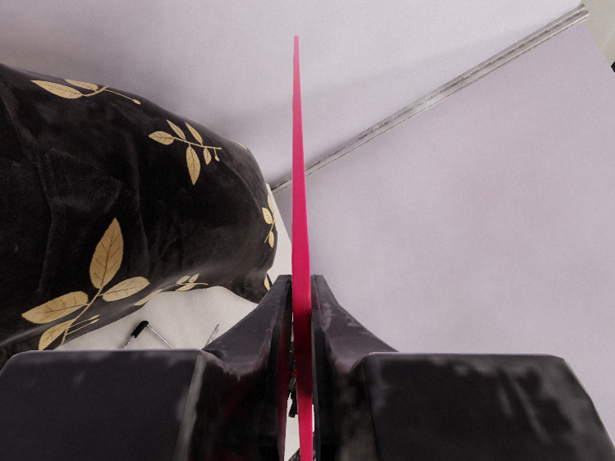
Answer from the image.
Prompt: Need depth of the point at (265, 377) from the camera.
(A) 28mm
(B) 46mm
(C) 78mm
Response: C

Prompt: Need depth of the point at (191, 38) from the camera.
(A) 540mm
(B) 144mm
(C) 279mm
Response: A

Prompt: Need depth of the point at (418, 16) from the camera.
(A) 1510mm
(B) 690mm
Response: B

